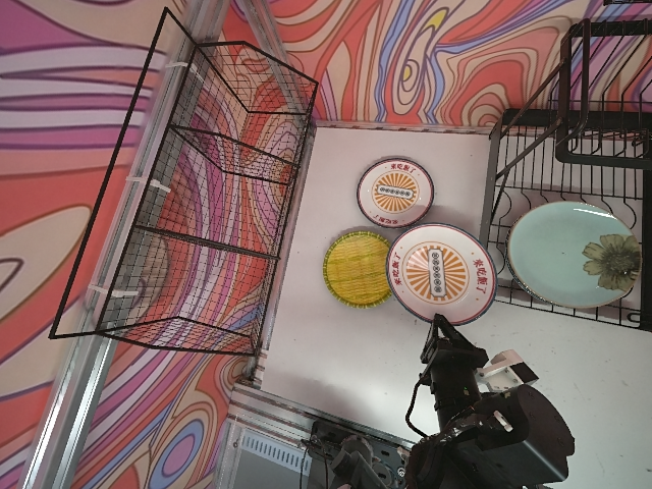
The depth of the pale green plate at pixel 554,240 is 46cm.
The actual distance between point 637,382 and the black dish rack at pixel 596,120 is close to 51cm.
Of the black wire basket at pixel 111,165 and the black dish rack at pixel 596,120, the shallower in depth is the black wire basket.
Of the two, the white plate at pixel 423,260 and the yellow patterned plate at pixel 357,284, the farther is the yellow patterned plate.
Comparing how far point 321,325 and point 160,210 are from the camera, the farther is point 321,325.
